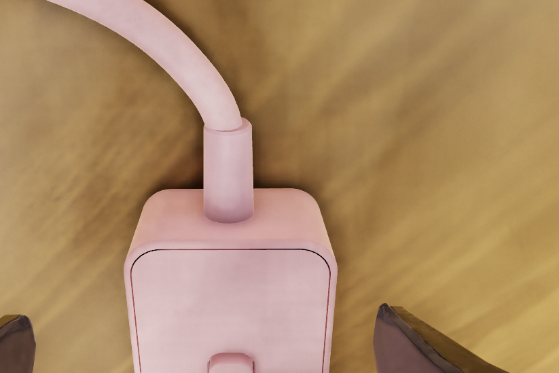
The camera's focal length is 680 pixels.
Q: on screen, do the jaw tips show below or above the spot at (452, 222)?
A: Below
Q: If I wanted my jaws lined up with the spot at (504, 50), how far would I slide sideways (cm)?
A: Right 6 cm
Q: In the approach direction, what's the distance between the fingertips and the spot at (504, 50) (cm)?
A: 4 cm
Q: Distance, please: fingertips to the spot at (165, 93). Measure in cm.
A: 5 cm
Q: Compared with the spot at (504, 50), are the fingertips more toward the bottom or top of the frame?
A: Bottom
